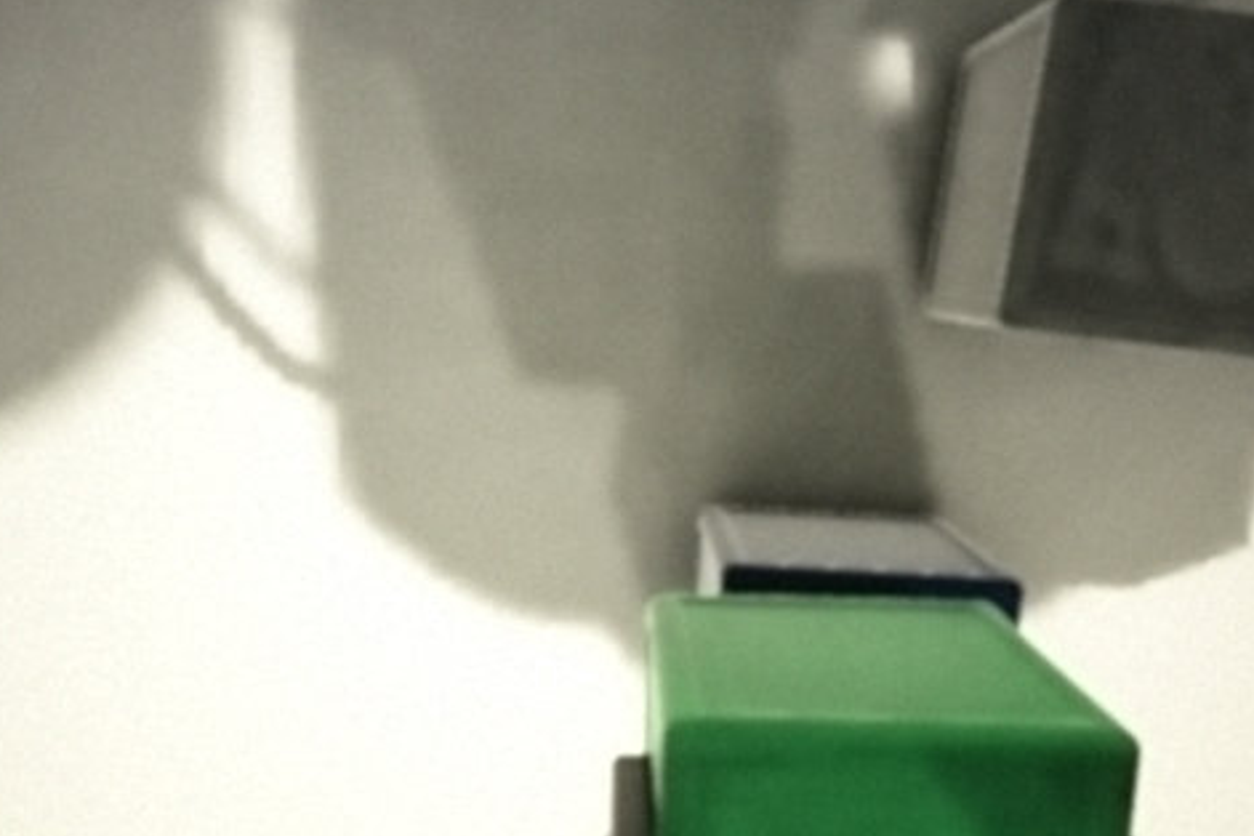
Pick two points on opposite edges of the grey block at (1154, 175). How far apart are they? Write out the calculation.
Actual size ≈ 5.2 cm
Opposite edges: (1134, 342), (1176, 2)
Size in pixels = √((1176 - 1134)² + (342 - 2)²) = 343 px
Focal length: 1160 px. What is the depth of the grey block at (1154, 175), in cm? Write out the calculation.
Distance from the camera = focal length · actual size / size in pixels = 1160 · 5.2 / 343 = 17.6 cm
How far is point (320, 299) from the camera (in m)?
0.242
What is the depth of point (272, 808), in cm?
26.4
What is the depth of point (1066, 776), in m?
0.126
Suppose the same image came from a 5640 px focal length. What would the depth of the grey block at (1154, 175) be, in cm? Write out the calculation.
Distance from the camera = focal length · actual size / size in pixels = 5640 · 5.2 / 343 = 85.5 cm
